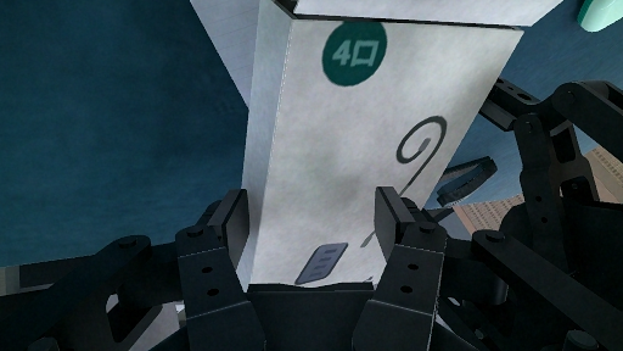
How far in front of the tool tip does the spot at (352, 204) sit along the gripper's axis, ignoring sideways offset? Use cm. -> 1.8 centimeters
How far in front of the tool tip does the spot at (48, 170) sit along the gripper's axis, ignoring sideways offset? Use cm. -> 5.1 centimeters
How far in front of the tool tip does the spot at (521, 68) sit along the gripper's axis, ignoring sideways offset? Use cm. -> 21.0 centimeters
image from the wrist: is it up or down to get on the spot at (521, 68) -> up
